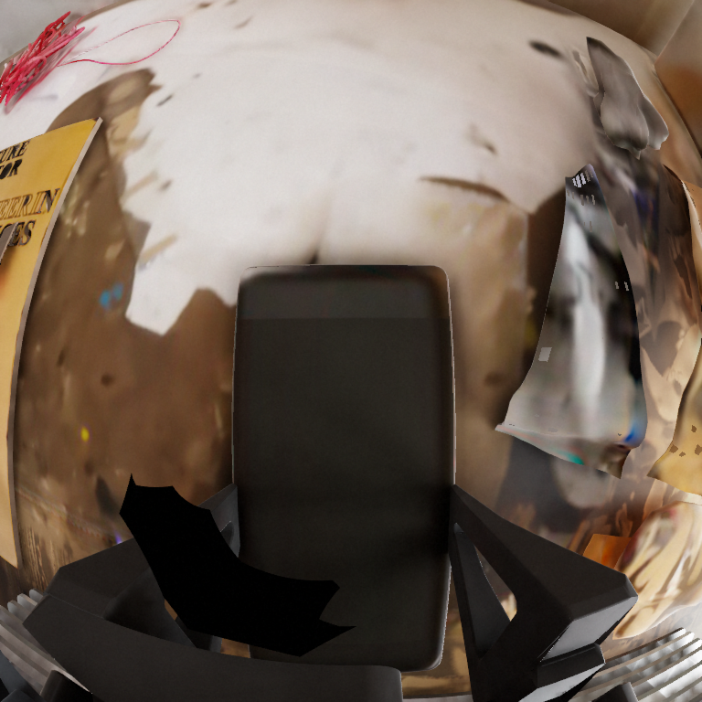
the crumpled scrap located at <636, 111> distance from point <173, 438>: 29 cm
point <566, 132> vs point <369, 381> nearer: point <369, 381>
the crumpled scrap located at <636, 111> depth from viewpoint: 12 cm
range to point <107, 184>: 15 cm
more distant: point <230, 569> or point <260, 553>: point <260, 553>
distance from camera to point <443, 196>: 14 cm
